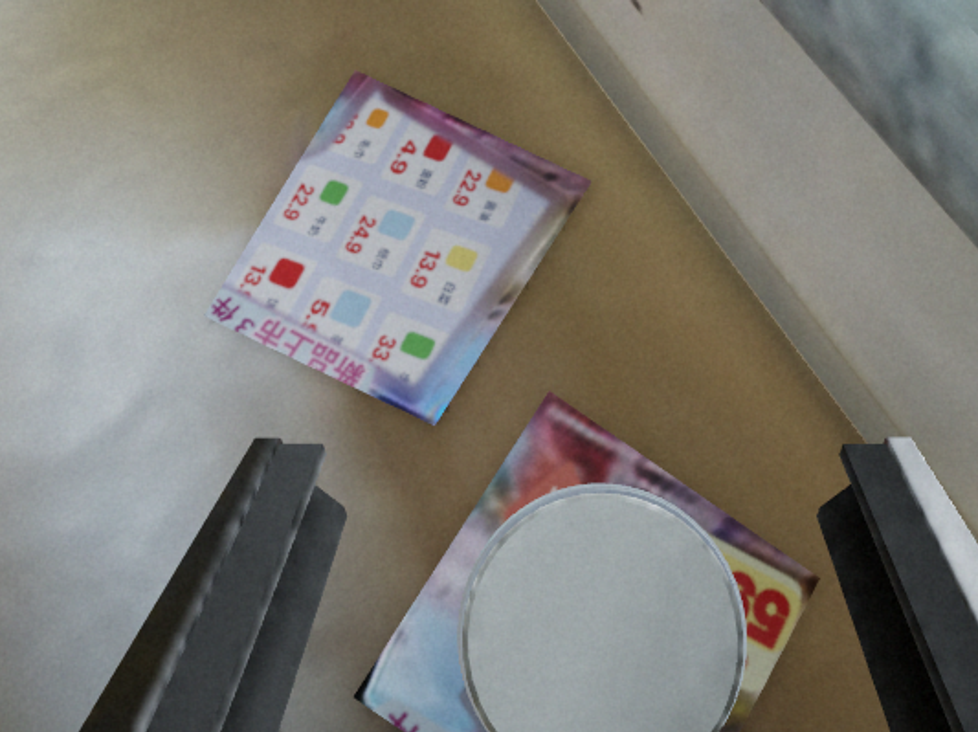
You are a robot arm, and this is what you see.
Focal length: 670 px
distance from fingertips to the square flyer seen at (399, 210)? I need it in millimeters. 216
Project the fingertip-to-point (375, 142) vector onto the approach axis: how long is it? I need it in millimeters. 225
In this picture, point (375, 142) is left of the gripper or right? left
